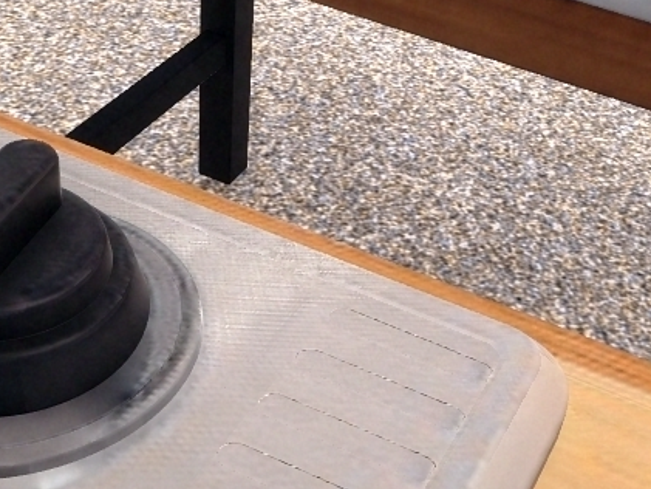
For the spot at column 288, row 234 versus the spot at column 350, row 341, closer to the camera is the spot at column 350, row 341.
The estimated depth of the spot at column 282, row 362 from the camera is 149 millimeters.
The spot at column 283, row 311 appears at a camera distance of 156 millimeters.
The spot at column 243, row 266 appears at a camera distance of 163 millimeters.
The camera depth at the spot at column 467, row 333 is 155 millimeters.
Judging by eye, the spot at column 467, row 365 is 151 millimeters from the camera.
